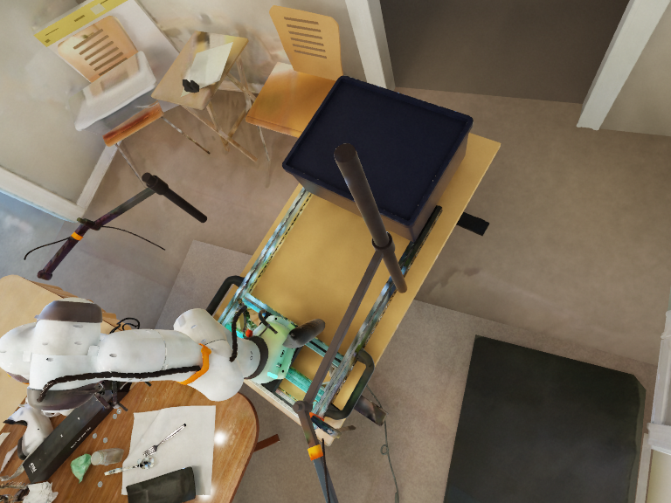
The long black box seen at (38,466) is how far from the camera (cm)? Answer: 148
Say the depth of the vr headset seen at (21,416). Answer in cm. Answer: 154
Quick one: depth of the surface at (423,354) (cm)? Answer: 208
Is the white placemat seen at (199,433) less than 90 cm out from the lens? (Y/N) Answer: N
depth of the surface at (146,234)
Answer in cm. Answer: 282
From the camera, how far is the surface at (539,309) (cm)? Answer: 201
How far is the surface at (202,346) from me, looking through this camera (cm)? Answer: 96
Please report the distance between the lens and the surface at (150,113). Answer in cm. Answer: 256
